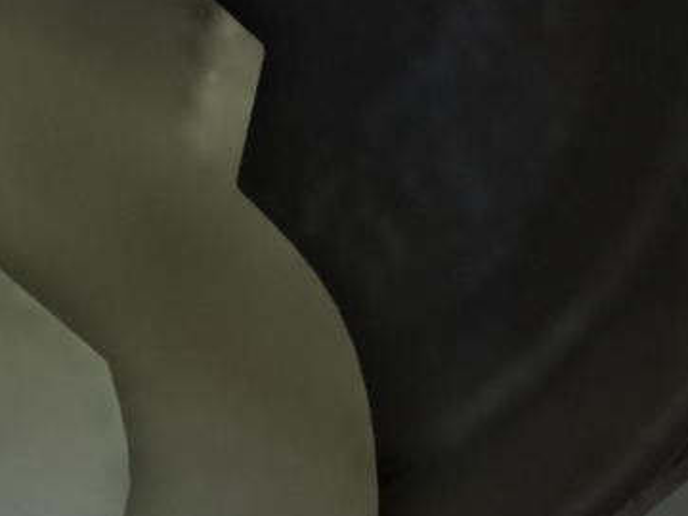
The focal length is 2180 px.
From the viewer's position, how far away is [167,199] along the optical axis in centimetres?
38.2

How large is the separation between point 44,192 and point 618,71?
4.04 inches

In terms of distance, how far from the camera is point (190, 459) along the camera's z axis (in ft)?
1.234

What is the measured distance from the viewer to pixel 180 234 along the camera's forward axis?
38.2cm

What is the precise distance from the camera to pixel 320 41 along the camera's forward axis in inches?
16.33

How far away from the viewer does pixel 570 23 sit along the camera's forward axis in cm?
39.3

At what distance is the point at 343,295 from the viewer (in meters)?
0.430

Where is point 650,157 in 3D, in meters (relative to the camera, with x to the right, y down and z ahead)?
(0.053, -0.017, 0.376)

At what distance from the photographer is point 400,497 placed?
1.332ft

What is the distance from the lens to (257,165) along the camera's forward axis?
0.432 metres

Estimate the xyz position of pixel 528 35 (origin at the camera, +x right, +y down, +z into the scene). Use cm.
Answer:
(3.4, -4.1, 40.2)

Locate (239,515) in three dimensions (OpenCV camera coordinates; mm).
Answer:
(-18, 45, 379)

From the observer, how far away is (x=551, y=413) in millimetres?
389

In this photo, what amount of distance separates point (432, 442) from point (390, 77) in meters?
0.071
